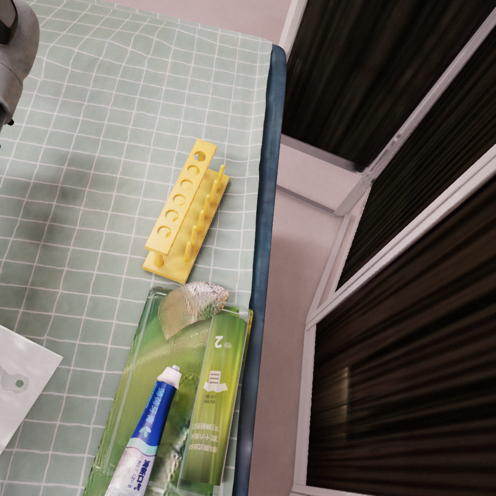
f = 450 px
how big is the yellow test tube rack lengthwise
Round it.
Maybe 0.24 m.
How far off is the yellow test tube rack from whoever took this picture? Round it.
I'd estimate 0.69 m.
